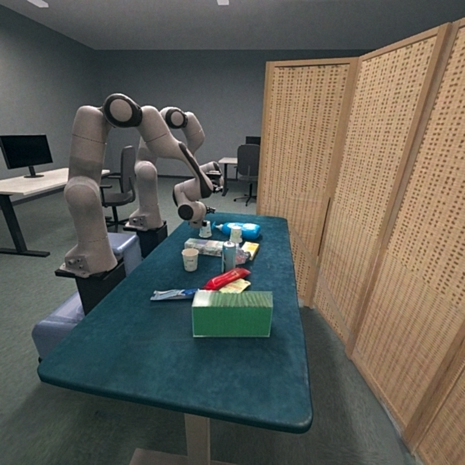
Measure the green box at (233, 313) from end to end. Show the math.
Physical size ≈ 23.2 cm
Endpoints: (192, 313), (272, 313)
Size in pixels = 272 - 192 = 80 px
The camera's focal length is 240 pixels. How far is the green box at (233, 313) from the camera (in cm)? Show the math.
Distance from the camera = focal length · physical size / size in pixels = 240 · 23.2 / 80 = 69.6 cm
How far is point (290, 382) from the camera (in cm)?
60.5
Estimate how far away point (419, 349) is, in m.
1.05
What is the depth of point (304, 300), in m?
2.00
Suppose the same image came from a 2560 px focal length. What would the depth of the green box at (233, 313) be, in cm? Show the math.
Distance from the camera = focal length · physical size / size in pixels = 2560 · 23.2 / 80 = 742.4 cm
